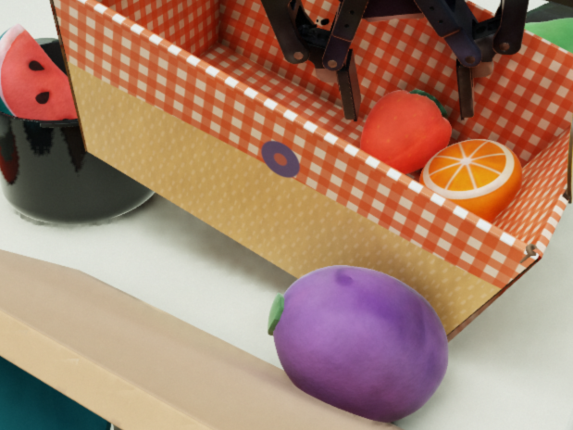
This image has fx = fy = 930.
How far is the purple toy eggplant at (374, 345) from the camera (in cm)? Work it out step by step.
True size ≈ 8.3 cm
Opposite edges: (271, 304), (445, 374)
Size in the image = √((445 − 271)² + (374 − 304)²) = 188 px
Depth = focal length × true size / size in the image = 930 × 8.3 / 188 = 41.1 cm
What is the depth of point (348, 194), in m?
0.42
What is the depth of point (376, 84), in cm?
56.9
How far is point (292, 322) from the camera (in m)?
0.40
